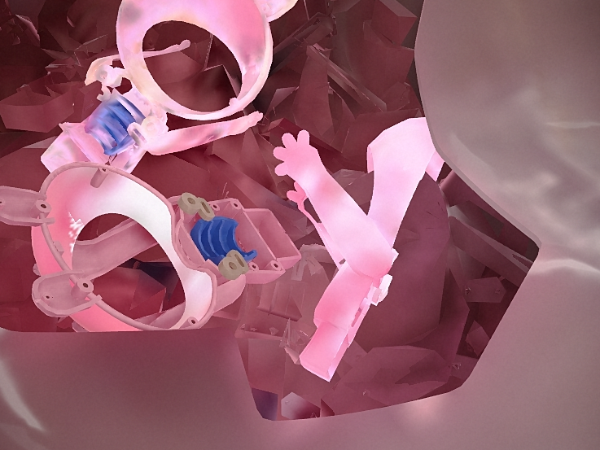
**Question:** Which object lies further away from the lens, the point at 186,19 or the point at 424,55?
a: the point at 186,19
b: the point at 424,55
**Answer:** a

**Question:** What's the z-distance of the point at 379,17 from the camera?
a: 31.7 centimeters
b: 14.6 centimeters
**Answer:** a

**Question:** Distance of the point at 379,17 relative to the point at 424,55?
a: 12.3 centimeters
b: 7.0 centimeters
**Answer:** a

**Question:** Is it more than 30 centimeters from the camera to the point at 513,163?
a: No
b: Yes
**Answer:** a

